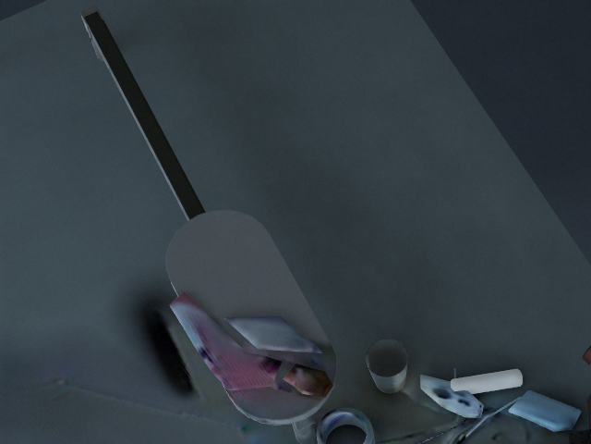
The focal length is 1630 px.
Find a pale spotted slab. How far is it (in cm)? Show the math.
Position in the image: (464, 404)
Edge pixels: (471, 376), (473, 418)
Apparent size = sqrt((473 - 471)^2 + (418 - 376)^2) = 42 px
Real size: about 7.6 cm
Distance from the camera = focal length * real size / apparent size = 1630 * 7.6 / 42 = 295.0 cm
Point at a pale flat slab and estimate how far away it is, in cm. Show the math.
Position in the image: (277, 339)
Edge pixels: (272, 350), (275, 316)
Apparent size = sqrt((275 - 272)^2 + (350 - 316)^2) = 34 px
Real size: about 6.3 cm
Distance from the camera = focal length * real size / apparent size = 1630 * 6.3 / 34 = 302.0 cm
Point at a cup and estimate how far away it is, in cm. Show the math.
Position in the image: (385, 358)
Edge pixels: (386, 338), (386, 393)
Apparent size = 393 - 338 = 55 px
Real size: about 10.5 cm
Distance from the camera = focal length * real size / apparent size = 1630 * 10.5 / 55 = 311.2 cm
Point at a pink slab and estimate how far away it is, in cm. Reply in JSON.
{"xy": [245, 374], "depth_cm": 284.3}
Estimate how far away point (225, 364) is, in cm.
285.7
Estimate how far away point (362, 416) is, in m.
2.895
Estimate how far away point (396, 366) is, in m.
2.989
